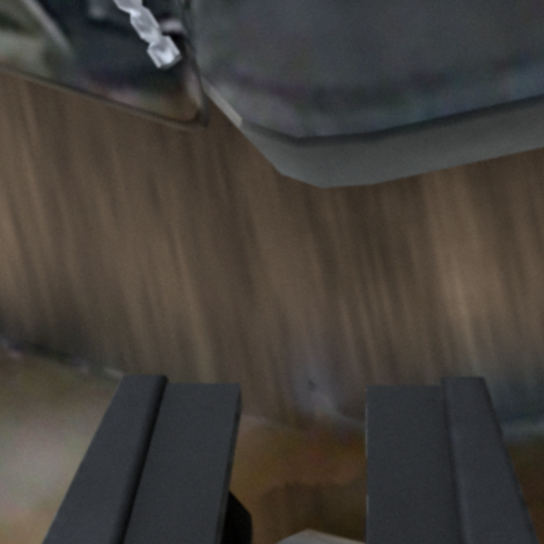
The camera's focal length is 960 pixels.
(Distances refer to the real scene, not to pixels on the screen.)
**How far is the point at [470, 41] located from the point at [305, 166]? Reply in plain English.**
It's about 37 millimetres.

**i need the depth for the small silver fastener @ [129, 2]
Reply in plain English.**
Somewhere near 124 millimetres.

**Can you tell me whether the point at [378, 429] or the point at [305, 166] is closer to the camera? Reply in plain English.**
Looks like the point at [378, 429].

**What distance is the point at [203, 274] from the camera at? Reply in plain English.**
Depth: 190 millimetres.

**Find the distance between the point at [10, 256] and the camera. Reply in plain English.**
I'd say 194 millimetres.

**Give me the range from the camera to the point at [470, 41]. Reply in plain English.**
122 millimetres from the camera.

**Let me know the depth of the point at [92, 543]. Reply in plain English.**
It's 79 millimetres away.

